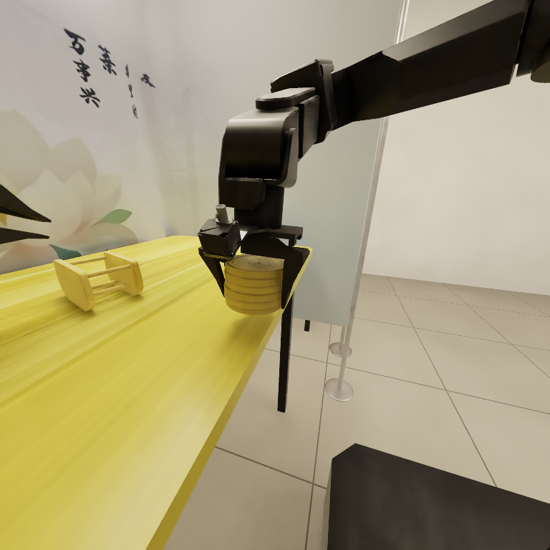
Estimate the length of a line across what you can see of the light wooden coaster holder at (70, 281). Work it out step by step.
Physical span ≈ 12.6 cm
Opposite edges: (61, 287), (140, 271)
Span in pixels = √((140 - 61)² + (287 - 271)²) = 81 px
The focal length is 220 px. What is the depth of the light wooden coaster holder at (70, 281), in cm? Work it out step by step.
Distance from the camera = focal length × physical span / span in pixels = 220 × 12.6 / 81 = 34.2 cm
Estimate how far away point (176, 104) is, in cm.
80.0
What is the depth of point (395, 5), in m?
0.561
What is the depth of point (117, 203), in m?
0.676
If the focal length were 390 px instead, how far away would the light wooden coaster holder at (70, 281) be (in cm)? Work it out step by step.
Distance from the camera = focal length × physical span / span in pixels = 390 × 12.6 / 81 = 60.7 cm
